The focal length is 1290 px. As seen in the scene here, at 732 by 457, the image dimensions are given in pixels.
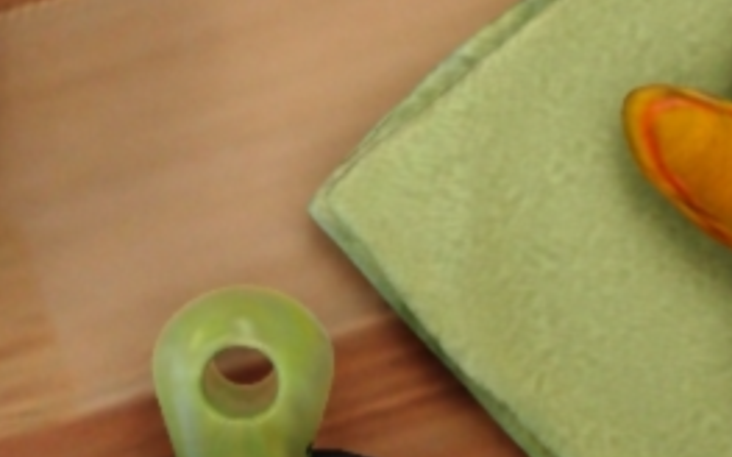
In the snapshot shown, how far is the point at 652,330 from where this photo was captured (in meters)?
0.19

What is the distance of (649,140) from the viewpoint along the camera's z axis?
0.18m

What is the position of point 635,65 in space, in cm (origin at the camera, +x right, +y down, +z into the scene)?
(3.8, -2.3, 18.3)

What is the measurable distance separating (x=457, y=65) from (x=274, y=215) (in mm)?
35

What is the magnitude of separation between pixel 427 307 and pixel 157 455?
0.155 ft

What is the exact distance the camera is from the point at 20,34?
0.18 m

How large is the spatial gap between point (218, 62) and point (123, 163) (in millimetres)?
20

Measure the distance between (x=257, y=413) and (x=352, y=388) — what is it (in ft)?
0.11

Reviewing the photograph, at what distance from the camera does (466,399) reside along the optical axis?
19.3cm

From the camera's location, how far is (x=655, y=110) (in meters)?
0.18

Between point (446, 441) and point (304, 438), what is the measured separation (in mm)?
36

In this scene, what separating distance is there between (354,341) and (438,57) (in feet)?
0.14

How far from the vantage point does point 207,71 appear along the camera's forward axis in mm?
186

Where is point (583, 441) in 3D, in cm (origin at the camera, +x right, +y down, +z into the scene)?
(3.1, 3.0, 18.7)

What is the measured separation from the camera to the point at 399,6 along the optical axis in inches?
7.36

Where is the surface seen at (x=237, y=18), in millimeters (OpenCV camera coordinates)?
(-19, -31, 186)

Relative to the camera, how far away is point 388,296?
7.25 inches

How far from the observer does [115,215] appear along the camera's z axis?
18.7cm
